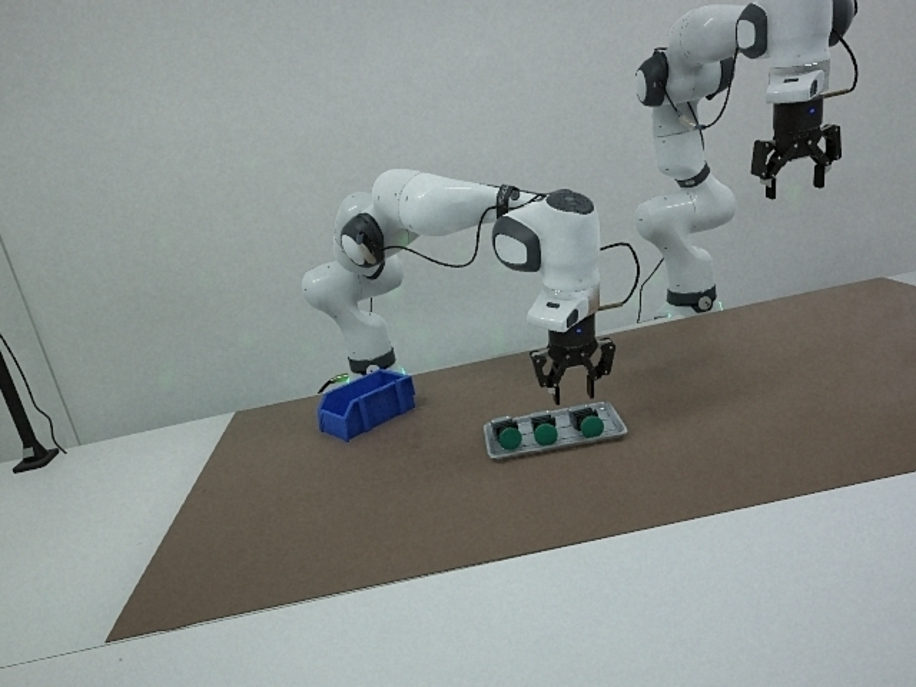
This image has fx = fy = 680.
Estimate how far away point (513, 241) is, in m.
1.040
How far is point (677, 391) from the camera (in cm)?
126.5
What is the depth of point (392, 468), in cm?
118.7
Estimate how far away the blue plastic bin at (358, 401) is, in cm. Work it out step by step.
True size ~ 21.0 cm
Opposite edges: (319, 425), (412, 383)
Size in pixels = sqrt((412 - 319)**2 + (425 - 383)**2) = 102 px
Depth = focal length * true size / size in pixels = 680 * 21.0 / 102 = 140.0 cm
